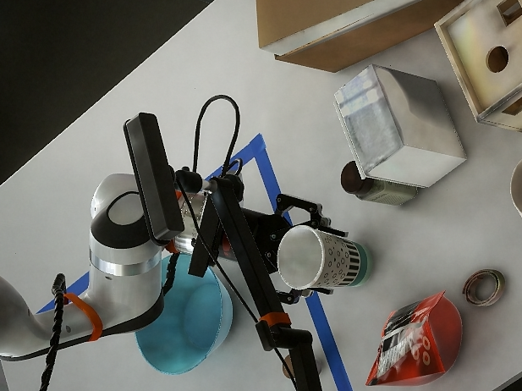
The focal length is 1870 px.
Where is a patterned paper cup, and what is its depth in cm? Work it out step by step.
Location: (310, 263)
Edge pixels: (277, 257), (372, 257)
Size in the image = 372 - 277 = 95 px
Actual size ≈ 13.2 cm
Distance from the camera = focal length × actual size / size in the image = 1870 × 13.2 / 95 = 259.8 cm
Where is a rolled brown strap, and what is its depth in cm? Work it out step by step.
Location: (498, 277)
Edge pixels: (469, 302), (499, 272)
Size in the image = √((499 - 469)² + (302 - 272)²) = 42 px
Actual size ≈ 5.8 cm
Distance from the camera = focal length × actual size / size in the image = 1870 × 5.8 / 42 = 258.2 cm
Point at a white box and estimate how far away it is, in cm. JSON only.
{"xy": [420, 151], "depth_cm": 238.2}
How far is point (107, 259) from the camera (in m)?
2.447
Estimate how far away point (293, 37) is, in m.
2.483
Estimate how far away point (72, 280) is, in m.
2.895
